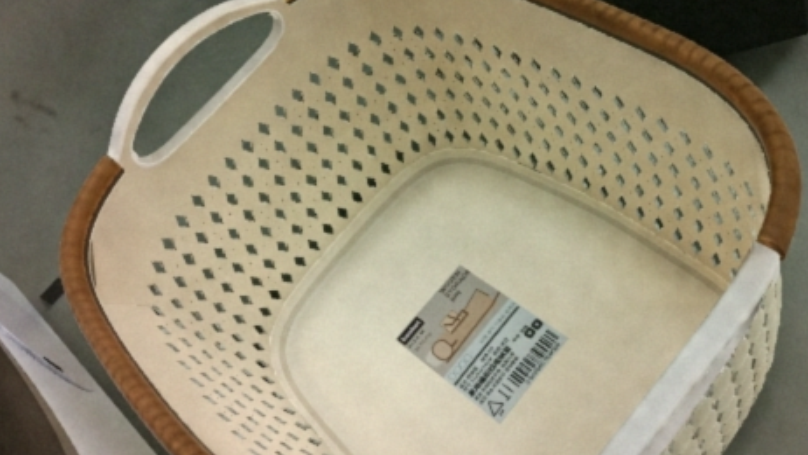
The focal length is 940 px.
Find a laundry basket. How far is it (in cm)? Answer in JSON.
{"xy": [553, 448], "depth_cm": 43.4}
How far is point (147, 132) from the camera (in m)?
0.688
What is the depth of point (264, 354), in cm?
51.5
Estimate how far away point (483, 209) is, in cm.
53.0
